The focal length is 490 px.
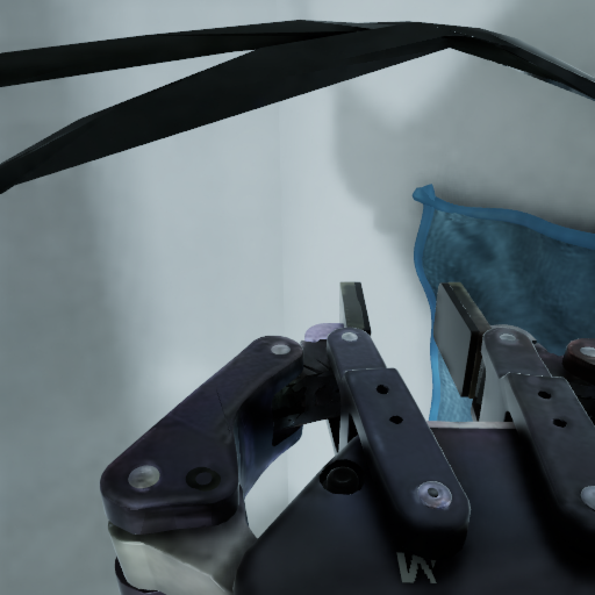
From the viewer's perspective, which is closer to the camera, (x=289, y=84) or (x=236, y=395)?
(x=289, y=84)

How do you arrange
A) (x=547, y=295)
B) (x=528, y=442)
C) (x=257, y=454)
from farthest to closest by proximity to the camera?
(x=547, y=295)
(x=257, y=454)
(x=528, y=442)

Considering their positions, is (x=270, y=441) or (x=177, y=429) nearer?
(x=177, y=429)

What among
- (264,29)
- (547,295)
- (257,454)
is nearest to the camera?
(264,29)

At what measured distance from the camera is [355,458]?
91mm

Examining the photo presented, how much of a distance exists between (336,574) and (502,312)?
127 mm

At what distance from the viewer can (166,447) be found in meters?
0.090

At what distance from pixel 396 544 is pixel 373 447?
0.015m

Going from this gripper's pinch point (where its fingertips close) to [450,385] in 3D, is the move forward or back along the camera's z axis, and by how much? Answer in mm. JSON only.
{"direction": "forward", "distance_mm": 41}

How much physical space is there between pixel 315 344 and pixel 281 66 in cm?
8.1

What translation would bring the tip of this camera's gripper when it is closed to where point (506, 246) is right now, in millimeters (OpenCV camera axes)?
(40, -21, 2)

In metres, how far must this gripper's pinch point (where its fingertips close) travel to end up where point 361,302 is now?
0.026

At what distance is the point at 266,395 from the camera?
0.110 metres

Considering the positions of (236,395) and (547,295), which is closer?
(236,395)

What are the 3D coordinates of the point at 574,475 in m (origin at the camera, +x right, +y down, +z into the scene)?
(0.045, 0.029, 0.078)

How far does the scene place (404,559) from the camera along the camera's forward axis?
0.072m

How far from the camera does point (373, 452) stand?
8.3 cm

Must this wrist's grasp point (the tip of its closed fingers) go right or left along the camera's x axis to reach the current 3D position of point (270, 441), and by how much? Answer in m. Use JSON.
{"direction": "left", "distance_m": 0.041}

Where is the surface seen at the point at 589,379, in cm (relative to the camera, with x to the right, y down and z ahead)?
(7.0, 2.0, 11.6)

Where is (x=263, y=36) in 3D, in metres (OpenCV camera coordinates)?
(-0.005, -0.037, 0.068)

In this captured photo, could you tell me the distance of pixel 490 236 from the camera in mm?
176

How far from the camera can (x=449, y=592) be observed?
6.7 cm

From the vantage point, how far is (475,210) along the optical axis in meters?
0.177

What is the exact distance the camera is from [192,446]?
3.55 inches

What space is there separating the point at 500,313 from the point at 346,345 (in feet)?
0.256
